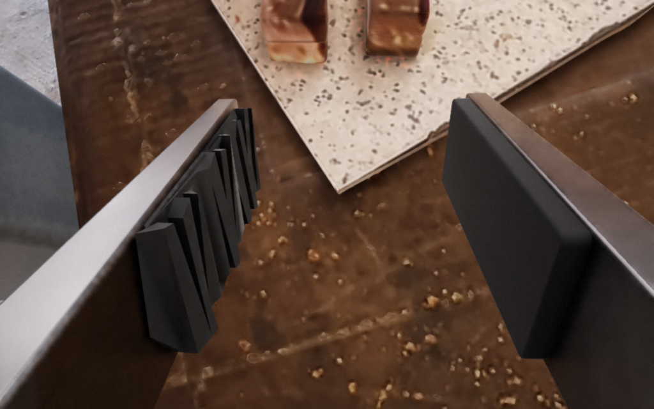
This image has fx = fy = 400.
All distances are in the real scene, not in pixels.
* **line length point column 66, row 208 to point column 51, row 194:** 0.02 m
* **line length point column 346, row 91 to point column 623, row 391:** 0.20 m
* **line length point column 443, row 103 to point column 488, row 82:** 0.03 m
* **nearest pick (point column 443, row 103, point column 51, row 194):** Point column 443, row 103
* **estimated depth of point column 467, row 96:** 0.08 m
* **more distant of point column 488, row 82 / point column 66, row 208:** Point column 66, row 208
